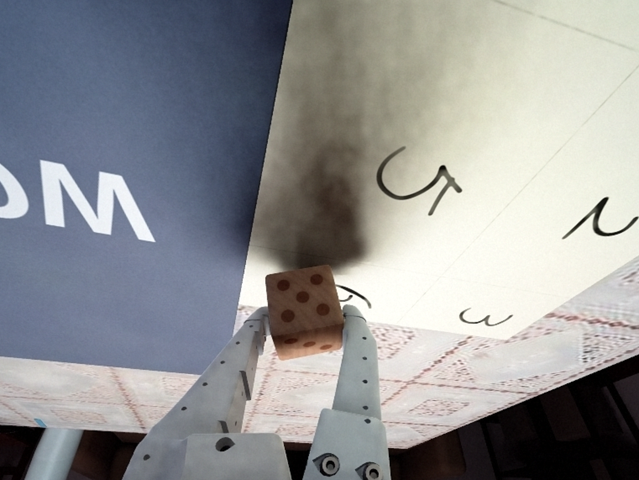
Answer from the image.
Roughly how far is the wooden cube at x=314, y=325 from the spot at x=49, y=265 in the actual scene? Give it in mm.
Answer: 147 millimeters
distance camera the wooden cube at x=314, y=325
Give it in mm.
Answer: 130 millimeters
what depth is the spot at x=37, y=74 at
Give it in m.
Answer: 0.102 meters
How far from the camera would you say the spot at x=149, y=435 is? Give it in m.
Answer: 0.093 meters
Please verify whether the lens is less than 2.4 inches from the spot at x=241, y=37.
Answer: no
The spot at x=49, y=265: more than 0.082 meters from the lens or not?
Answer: yes
